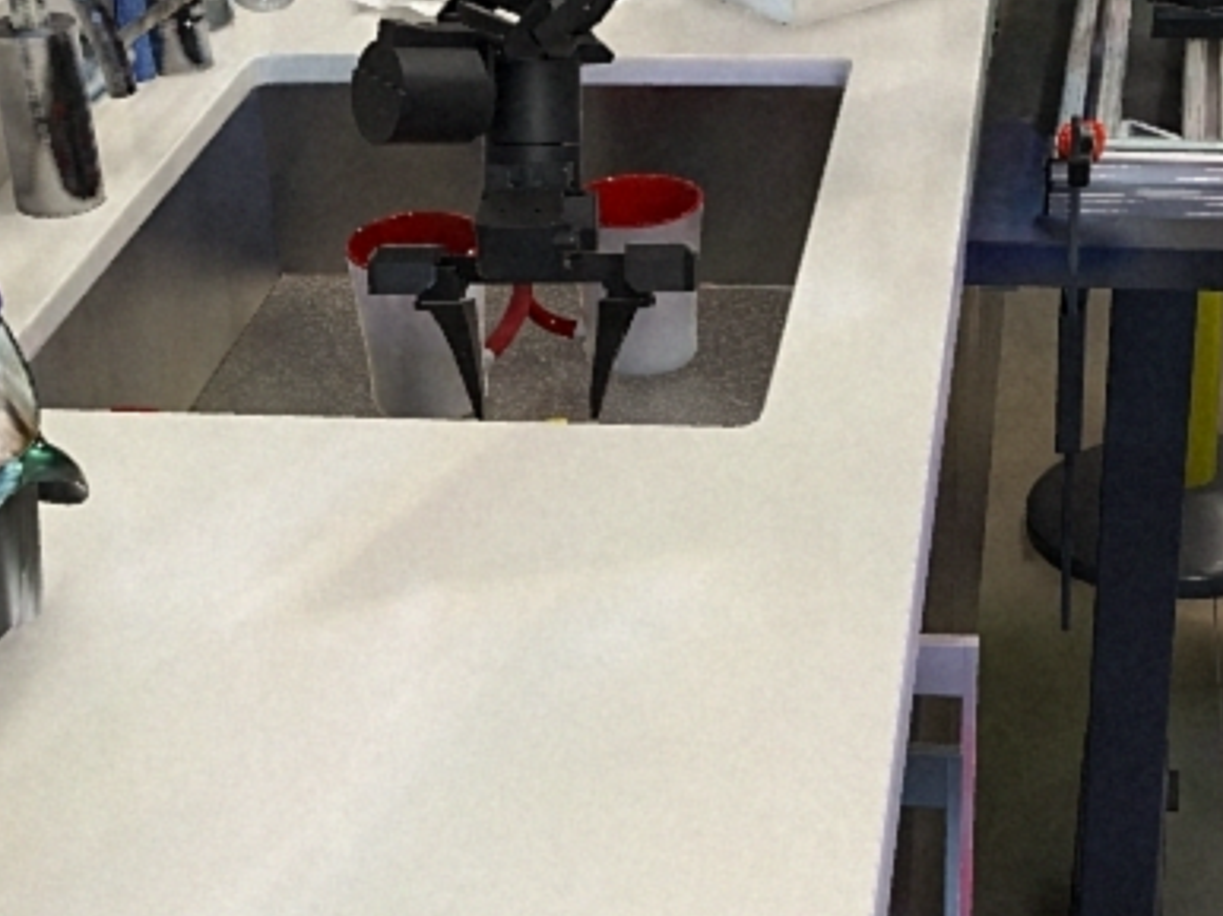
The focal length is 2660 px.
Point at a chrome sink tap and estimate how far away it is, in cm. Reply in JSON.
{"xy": [58, 128], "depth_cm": 155.8}
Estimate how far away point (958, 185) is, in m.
1.557
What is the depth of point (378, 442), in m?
1.304
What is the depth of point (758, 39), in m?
1.804
